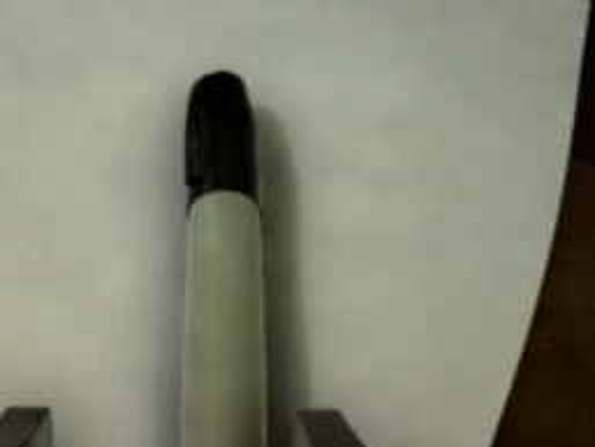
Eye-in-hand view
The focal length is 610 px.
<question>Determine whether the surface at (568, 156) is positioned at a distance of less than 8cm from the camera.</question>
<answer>no</answer>
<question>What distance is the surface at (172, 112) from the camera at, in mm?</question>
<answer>approximately 173mm</answer>
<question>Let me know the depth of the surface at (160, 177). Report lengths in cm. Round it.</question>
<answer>approximately 16cm</answer>
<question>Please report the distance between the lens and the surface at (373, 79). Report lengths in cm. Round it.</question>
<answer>approximately 19cm</answer>
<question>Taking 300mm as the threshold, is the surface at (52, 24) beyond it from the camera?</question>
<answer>no</answer>
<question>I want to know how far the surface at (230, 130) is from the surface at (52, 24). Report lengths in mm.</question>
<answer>approximately 104mm</answer>
